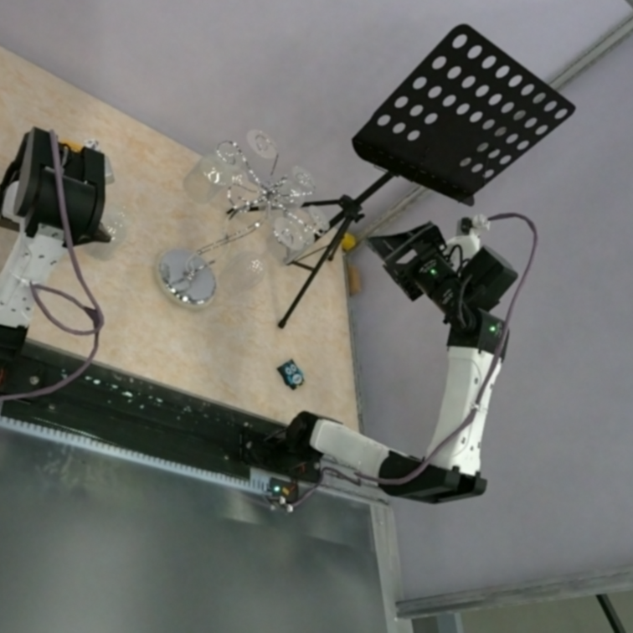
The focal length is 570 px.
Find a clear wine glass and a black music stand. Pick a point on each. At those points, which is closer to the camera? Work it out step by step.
Clear wine glass: pixel (195, 183), depth: about 105.2 cm
Black music stand: pixel (417, 159), depth: about 116.1 cm
Comparison: 105.2 < 116.1
Closer: clear wine glass
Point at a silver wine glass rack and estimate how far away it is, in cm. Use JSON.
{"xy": [183, 265], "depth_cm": 127.3}
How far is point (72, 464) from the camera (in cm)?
93.6
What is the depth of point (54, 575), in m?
0.84
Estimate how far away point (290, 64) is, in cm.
133.1
